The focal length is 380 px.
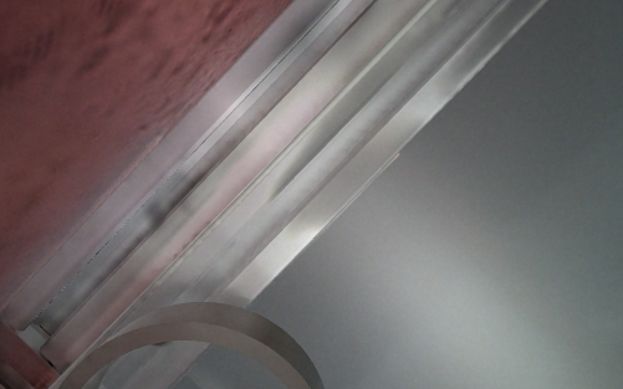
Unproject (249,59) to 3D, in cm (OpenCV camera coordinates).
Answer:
(-2.1, -4.4, 12.6)

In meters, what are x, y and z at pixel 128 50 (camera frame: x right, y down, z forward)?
(-0.038, -0.030, 0.080)

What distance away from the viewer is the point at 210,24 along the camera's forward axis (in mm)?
98

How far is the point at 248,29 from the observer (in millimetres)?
117

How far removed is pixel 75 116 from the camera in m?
0.08

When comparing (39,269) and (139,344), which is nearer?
(139,344)

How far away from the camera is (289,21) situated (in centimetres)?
12.7

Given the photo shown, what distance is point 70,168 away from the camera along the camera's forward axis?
0.311ft

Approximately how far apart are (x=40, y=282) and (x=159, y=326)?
0.06m

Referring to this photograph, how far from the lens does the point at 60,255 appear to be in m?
0.13

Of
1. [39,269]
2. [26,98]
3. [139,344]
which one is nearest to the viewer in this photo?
[26,98]

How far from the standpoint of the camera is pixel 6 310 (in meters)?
0.12

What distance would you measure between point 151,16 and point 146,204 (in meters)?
0.07

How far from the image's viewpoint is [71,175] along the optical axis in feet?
0.32

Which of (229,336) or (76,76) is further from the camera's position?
(229,336)

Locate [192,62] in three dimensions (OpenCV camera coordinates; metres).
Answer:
(-0.033, -0.035, 0.105)

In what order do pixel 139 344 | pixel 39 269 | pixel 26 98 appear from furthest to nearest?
pixel 39 269 > pixel 139 344 > pixel 26 98

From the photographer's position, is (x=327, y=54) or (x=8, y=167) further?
(x=327, y=54)

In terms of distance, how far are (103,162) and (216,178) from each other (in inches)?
1.31

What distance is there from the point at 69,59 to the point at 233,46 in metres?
0.06

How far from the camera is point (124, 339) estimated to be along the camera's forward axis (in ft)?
0.32
